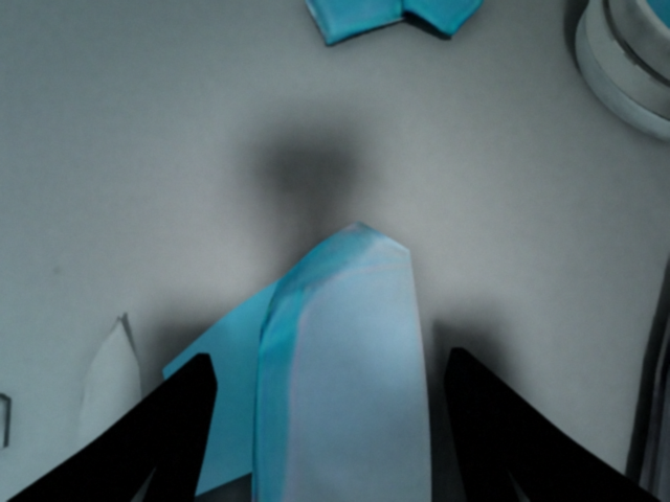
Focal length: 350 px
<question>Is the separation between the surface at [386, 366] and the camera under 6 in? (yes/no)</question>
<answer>yes</answer>
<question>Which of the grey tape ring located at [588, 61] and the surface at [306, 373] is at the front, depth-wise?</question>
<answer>the surface at [306, 373]</answer>
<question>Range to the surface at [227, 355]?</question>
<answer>approx. 4.2 in</answer>
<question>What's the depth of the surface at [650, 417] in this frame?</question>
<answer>approx. 3.6 in</answer>
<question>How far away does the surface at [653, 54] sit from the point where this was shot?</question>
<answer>approx. 4.0 in</answer>
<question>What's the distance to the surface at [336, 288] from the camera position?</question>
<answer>approx. 4.1 in</answer>
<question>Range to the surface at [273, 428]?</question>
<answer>approx. 3.8 in</answer>
